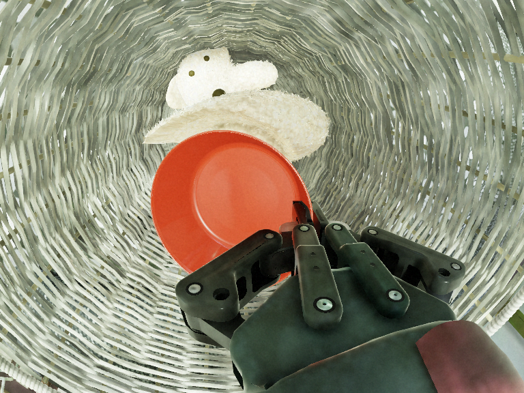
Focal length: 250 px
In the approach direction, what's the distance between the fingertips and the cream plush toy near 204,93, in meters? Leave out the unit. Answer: 0.069
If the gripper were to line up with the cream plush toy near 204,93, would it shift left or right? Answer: left
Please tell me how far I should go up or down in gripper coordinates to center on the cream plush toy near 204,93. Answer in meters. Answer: up 0.084
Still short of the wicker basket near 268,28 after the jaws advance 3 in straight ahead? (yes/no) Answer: No
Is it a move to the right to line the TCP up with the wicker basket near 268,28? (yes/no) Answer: No
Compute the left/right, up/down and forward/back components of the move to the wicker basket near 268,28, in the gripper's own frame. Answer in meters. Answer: left 0.023, up 0.134, forward 0.039
